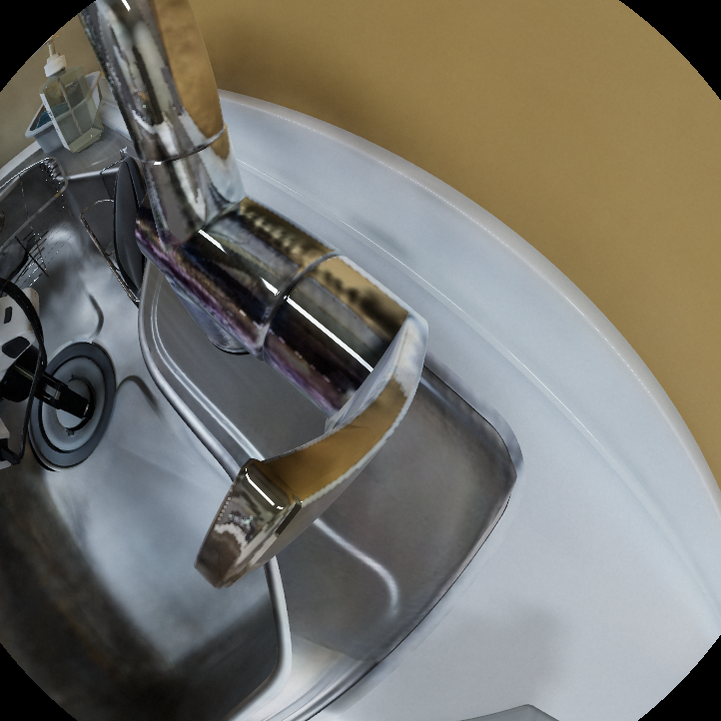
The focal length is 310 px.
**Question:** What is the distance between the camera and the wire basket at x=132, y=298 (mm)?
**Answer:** 220

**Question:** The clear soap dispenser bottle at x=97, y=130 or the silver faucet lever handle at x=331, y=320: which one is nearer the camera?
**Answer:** silver faucet lever handle

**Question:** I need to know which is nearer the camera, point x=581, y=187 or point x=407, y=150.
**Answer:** point x=581, y=187

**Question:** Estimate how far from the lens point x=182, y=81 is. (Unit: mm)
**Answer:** 47

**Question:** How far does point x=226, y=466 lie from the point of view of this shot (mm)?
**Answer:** 146

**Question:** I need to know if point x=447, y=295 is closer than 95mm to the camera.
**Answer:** nope

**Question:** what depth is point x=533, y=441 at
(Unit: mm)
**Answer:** 166

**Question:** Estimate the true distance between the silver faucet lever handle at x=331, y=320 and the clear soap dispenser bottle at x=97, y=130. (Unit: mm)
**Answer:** 540

